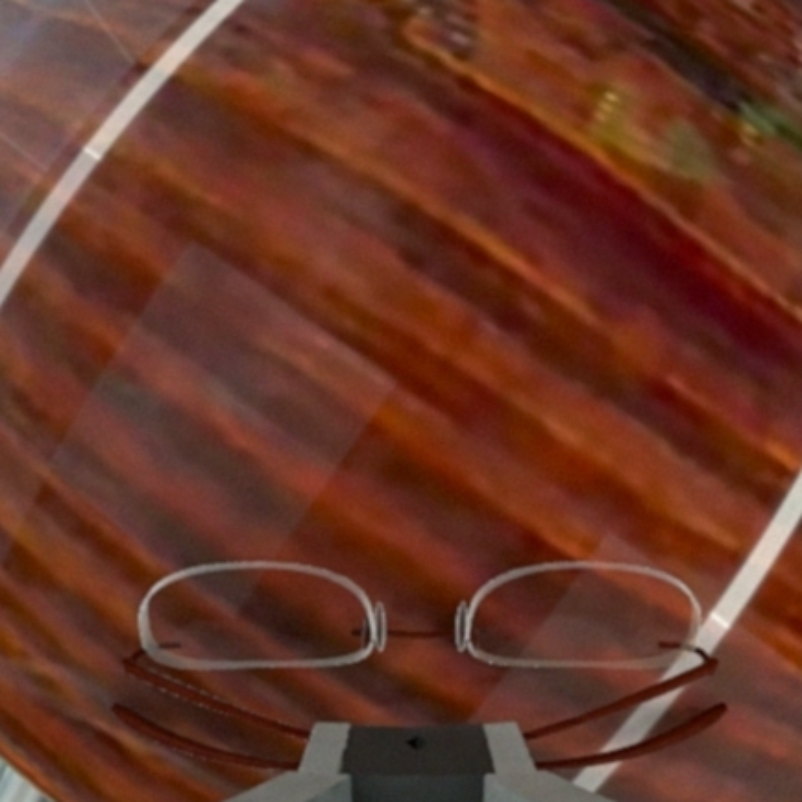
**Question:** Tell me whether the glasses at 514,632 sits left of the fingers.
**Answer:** No.

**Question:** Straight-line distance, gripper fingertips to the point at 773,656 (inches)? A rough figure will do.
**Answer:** About 4 inches from the point at 773,656.

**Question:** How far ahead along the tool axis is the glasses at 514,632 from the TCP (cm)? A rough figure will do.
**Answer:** Still 4 centimeters.

